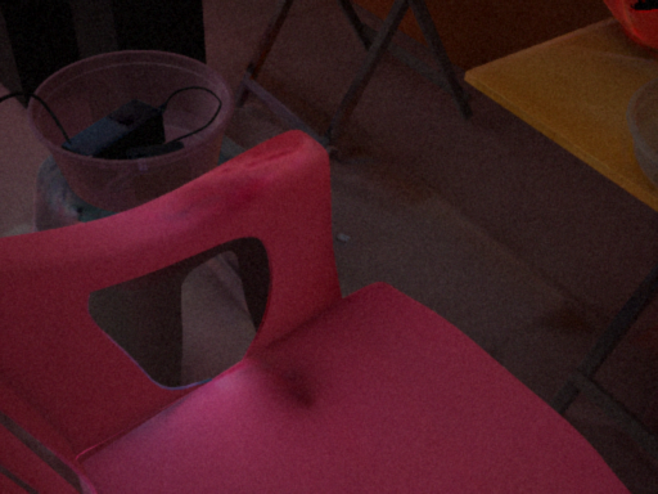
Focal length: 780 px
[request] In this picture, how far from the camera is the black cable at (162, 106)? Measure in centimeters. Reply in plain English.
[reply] In this image, the depth of the black cable at (162, 106) is roughly 102.4 cm.
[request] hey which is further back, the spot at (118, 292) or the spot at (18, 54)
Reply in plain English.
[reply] When the spot at (118, 292) and the spot at (18, 54) are compared by camera distance, the farther is the spot at (18, 54).
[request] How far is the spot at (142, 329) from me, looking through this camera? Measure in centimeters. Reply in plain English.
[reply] The spot at (142, 329) is at a depth of 96.9 cm.
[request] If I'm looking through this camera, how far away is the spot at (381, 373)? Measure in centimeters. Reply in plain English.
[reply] Along the camera's viewing axis, the spot at (381, 373) is 77.3 cm out.
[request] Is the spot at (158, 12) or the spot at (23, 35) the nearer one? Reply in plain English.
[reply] Of the two, the spot at (158, 12) and the spot at (23, 35), the one nearest the camera is the spot at (158, 12).
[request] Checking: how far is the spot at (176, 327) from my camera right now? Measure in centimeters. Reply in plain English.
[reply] The z-distance from the camera to the spot at (176, 327) is 100.1 cm.
